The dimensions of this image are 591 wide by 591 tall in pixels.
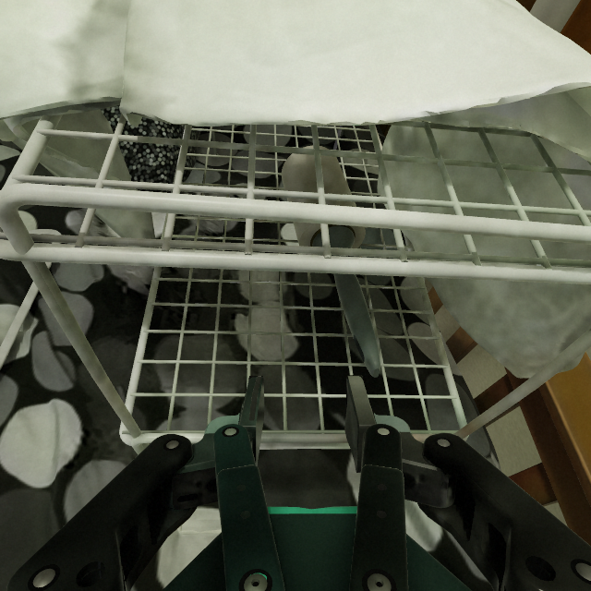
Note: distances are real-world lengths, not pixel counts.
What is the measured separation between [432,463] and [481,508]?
0.060 feet

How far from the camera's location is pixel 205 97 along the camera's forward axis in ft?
0.443

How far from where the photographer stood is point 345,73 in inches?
5.51

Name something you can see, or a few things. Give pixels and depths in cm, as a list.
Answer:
- wire shelf (34,255): 12.7 cm
- white clothes hanger (5,350): 42.8 cm
- white wire rack (311,435): 26.7 cm
- utensil (363,319): 30.1 cm

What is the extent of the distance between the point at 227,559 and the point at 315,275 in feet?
1.556

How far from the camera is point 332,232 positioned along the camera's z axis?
0.346 metres

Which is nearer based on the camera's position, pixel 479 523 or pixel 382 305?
pixel 479 523

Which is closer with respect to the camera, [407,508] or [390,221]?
[390,221]

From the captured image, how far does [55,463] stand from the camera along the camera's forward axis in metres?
0.378

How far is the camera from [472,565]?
1.227 feet

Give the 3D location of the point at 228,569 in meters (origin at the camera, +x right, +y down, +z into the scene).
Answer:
(-0.014, 0.059, 0.087)

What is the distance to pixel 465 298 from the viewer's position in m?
0.346

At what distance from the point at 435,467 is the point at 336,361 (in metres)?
0.330

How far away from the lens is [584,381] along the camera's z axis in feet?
1.276

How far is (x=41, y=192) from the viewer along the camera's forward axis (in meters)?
0.111

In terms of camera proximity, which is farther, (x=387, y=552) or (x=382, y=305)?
(x=382, y=305)

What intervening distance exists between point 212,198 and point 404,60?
88mm

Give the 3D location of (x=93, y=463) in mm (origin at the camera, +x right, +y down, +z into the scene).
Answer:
(-186, 155, 373)
